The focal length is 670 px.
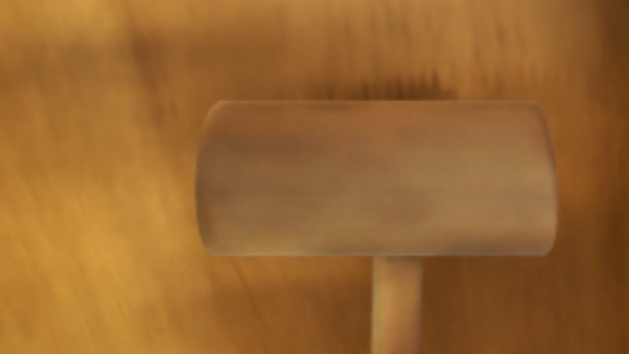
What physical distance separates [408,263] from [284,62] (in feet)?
0.240

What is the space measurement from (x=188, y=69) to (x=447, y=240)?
0.317ft

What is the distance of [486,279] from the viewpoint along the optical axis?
195 mm

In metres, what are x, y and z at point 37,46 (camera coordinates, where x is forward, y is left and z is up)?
(0.187, 0.074, 0.035)

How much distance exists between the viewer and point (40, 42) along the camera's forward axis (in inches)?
7.33

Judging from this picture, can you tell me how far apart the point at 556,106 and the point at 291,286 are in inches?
3.66

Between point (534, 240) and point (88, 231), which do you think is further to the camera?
point (88, 231)

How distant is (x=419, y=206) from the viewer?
0.377ft

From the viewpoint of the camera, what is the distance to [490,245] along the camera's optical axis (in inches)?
4.65

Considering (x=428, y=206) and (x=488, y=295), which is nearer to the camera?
(x=428, y=206)

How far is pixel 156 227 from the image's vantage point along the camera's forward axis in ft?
0.659

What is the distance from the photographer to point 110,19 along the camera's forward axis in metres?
0.182

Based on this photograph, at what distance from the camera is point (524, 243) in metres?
0.117

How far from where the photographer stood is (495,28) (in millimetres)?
171

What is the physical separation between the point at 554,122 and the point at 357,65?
56mm

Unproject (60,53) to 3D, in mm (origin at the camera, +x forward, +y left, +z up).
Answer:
(187, 68, 34)

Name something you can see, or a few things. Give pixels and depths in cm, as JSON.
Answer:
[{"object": "wooden mallet", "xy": [401, 202], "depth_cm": 11.5}]
